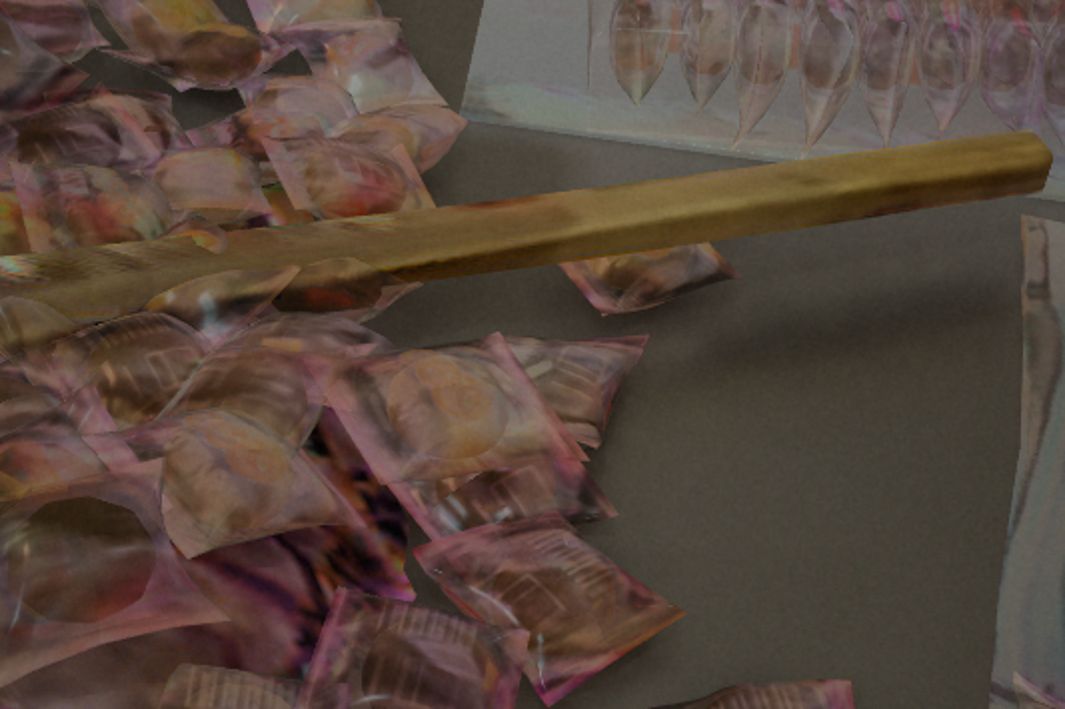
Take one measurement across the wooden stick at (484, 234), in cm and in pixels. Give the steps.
Actual span ≈ 3.4 cm
Opposite edges: (481, 202), (489, 273)
Span in the image = sqrt((489 - 481)^2 + (273 - 202)^2) = 71 px
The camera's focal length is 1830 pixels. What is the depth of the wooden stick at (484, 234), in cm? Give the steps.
Distance = focal length * actual span / span in the image = 1830 * 3.4 / 71 = 87.6 cm
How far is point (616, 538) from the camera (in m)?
0.810
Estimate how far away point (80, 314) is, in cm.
80.9
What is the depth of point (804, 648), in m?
0.769
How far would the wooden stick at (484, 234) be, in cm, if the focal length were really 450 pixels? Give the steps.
Distance = focal length * actual span / span in the image = 450 * 3.4 / 71 = 21.5 cm
